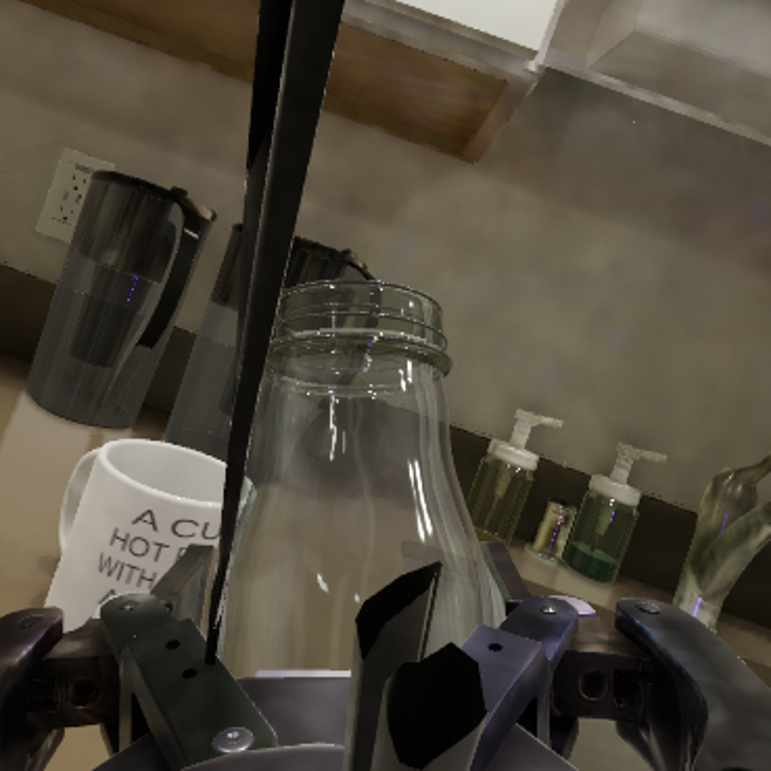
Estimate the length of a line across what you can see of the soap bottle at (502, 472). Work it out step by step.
Actual span ≈ 6.2 cm
Endpoints: (480, 462), (530, 485)
Apparent span = √((530 - 480)² + (485 - 462)²) = 55 px
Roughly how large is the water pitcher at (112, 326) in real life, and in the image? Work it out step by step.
Actual span ≈ 25.4 cm
Endpoints: (82, 423), (157, 186)
Apparent span = √((157 - 82)² + (423 - 186)²) = 249 px
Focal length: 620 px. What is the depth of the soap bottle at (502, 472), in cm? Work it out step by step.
Depth = focal length × actual span / apparent span = 620 × 6.2 / 55 = 69.9 cm
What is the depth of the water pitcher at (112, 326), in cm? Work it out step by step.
Depth = focal length × actual span / apparent span = 620 × 25.4 / 249 = 63.2 cm
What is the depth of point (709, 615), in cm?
69.5
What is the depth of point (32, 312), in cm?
81.1
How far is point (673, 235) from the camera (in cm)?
81.5
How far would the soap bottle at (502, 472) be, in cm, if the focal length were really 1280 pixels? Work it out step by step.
Depth = focal length × actual span / apparent span = 1280 × 6.2 / 55 = 144.3 cm
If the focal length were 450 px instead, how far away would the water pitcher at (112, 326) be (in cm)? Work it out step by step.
Depth = focal length × actual span / apparent span = 450 × 25.4 / 249 = 45.9 cm
